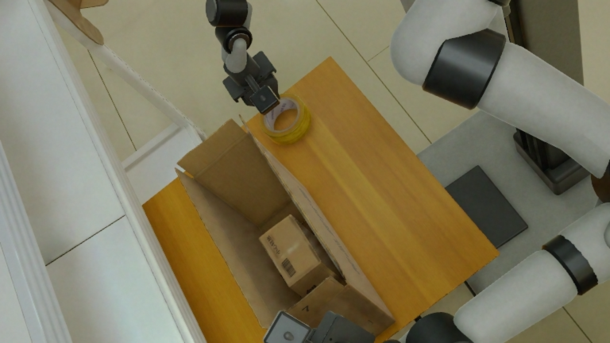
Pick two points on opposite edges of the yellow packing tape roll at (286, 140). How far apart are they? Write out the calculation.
Real size ≈ 10.5 cm
Opposite edges: (269, 138), (304, 103)
Size in pixels = √((304 - 269)² + (138 - 103)²) = 49 px
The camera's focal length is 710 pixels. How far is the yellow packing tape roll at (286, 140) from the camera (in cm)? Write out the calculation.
Distance = focal length · real size / size in pixels = 710 · 10.5 / 49 = 152.1 cm
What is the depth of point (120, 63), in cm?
190.5
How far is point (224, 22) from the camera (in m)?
1.252
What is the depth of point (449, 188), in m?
1.714
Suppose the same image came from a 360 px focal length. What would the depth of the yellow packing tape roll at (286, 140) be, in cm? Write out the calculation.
Distance = focal length · real size / size in pixels = 360 · 10.5 / 49 = 77.1 cm
